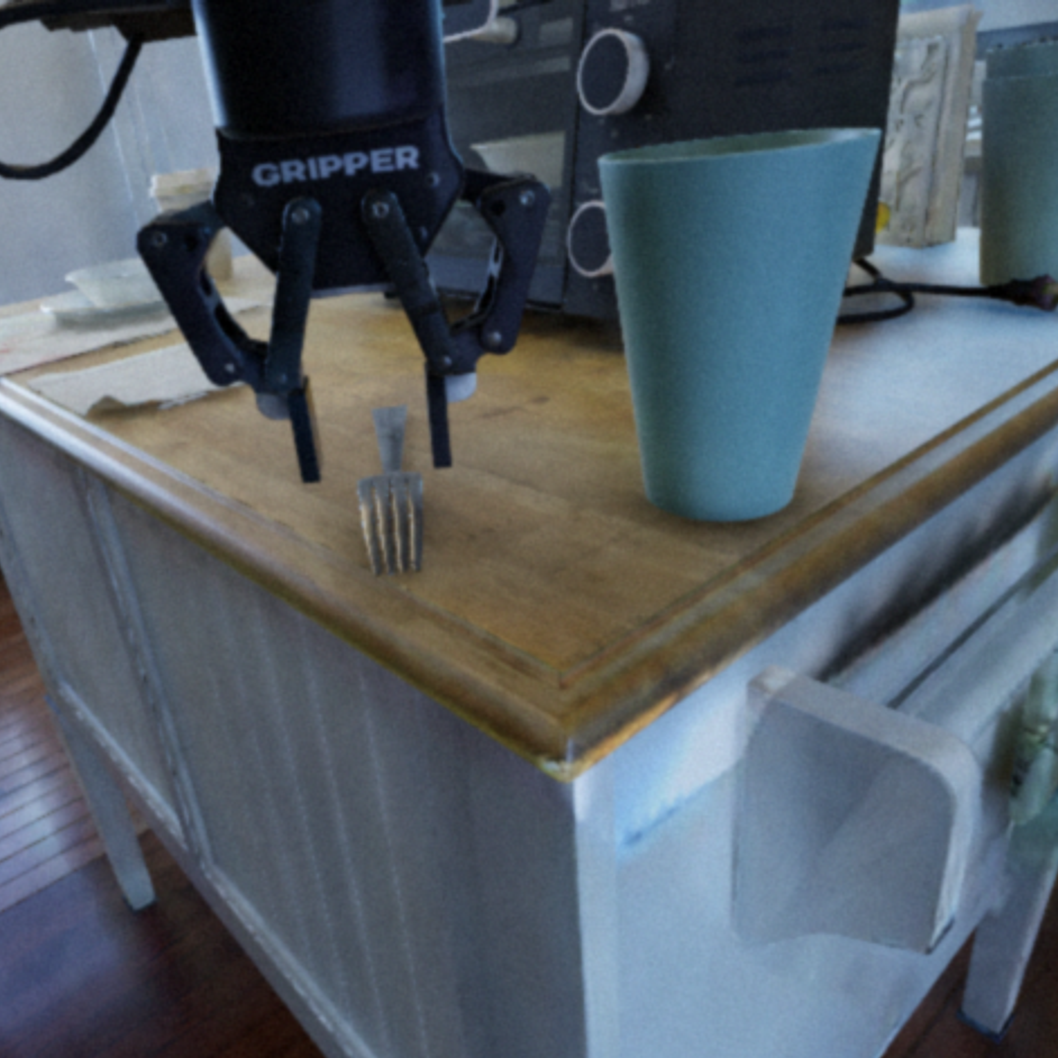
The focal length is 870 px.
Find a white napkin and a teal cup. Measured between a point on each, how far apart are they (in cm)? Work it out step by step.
White napkin: pixel (115, 389), depth ≈ 60.0 cm
Teal cup: pixel (728, 304), depth ≈ 28.1 cm
Difference across the image ≈ 30.8 cm
Depth difference = 60.0 - 28.1 = 31.9 cm
Straight-line distance = √(difference across the image² + depth difference²) = √(30.8² + 31.9²) = 44.3 cm
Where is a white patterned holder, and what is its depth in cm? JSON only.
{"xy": [928, 147], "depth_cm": 69.3}
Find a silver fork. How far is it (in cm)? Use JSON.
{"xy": [389, 425], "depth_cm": 46.7}
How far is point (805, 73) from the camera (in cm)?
52.3
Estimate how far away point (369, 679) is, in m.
0.403
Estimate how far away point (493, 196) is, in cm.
28.5
